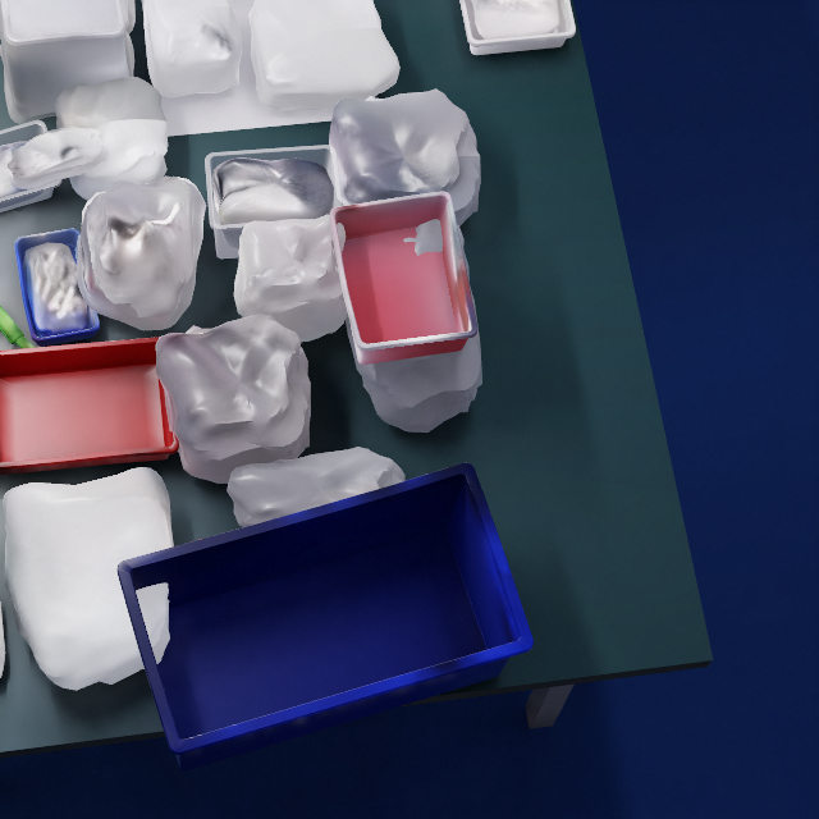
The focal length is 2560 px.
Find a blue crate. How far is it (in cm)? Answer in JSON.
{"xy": [335, 614], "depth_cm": 345.2}
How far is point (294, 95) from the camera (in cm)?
370.1
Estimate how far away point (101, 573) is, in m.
3.351
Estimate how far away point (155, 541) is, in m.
3.359
